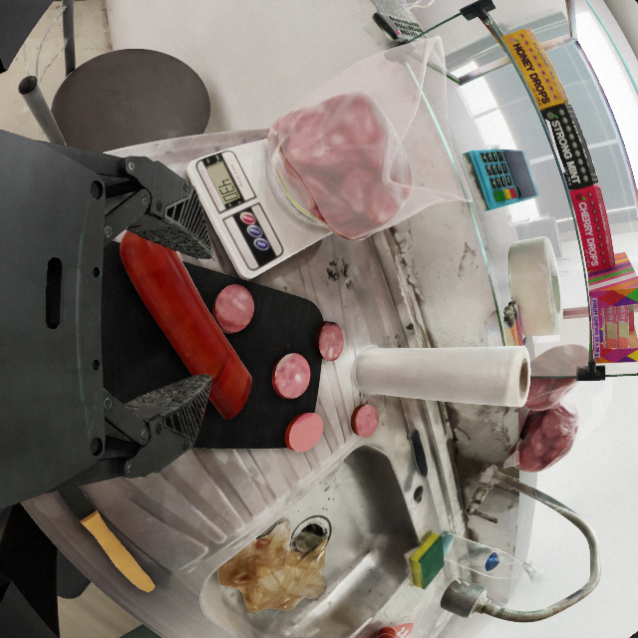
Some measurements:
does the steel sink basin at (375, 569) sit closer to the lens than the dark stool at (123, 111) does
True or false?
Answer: false
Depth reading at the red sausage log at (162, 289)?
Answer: 22.5cm
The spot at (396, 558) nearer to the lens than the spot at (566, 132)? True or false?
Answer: false
